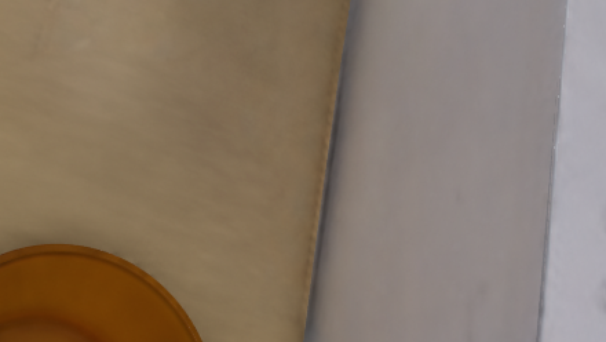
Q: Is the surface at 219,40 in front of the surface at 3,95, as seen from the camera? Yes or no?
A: no
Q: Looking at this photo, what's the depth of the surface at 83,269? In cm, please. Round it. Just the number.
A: 24
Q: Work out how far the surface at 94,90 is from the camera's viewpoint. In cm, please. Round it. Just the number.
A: 28
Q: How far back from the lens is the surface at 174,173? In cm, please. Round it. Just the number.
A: 28
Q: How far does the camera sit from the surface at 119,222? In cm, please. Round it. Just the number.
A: 27
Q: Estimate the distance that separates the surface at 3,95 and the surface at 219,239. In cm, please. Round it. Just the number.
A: 7
